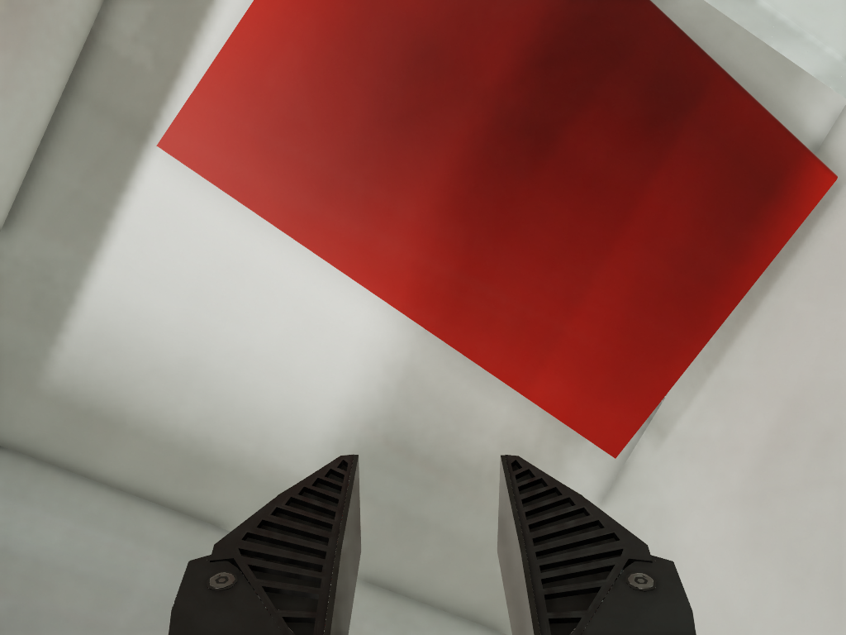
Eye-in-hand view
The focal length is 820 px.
**Question:** How far left or right, up or down, and forward or back must the fingertips move to reach the red rectangular block at column 582, row 249 (cm)?
**Answer:** right by 7.0, up by 1.9, forward by 18.2

**Question:** From the wrist cam's point of view, where is point column 728, row 521 relative to the gripper's aim, horizontally and vertically (cm)?
**Answer:** right by 13.3, down by 9.2

**Question:** Robot, how far forward along the gripper's pointing direction is point column 639, row 365 from your fingertips (cm)?
**Answer:** 18.5

